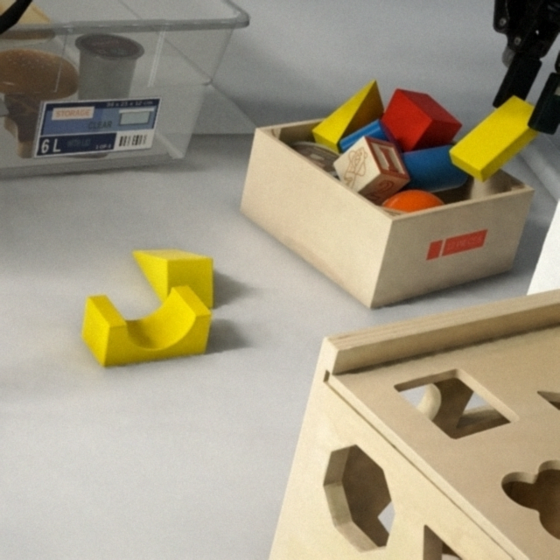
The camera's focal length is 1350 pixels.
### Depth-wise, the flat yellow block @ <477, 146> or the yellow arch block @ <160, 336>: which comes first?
the yellow arch block

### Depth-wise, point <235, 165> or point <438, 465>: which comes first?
point <438, 465>

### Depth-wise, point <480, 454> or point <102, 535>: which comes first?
point <480, 454>

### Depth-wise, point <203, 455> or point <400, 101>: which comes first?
point <203, 455>

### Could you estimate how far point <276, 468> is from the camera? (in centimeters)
~66.4 cm

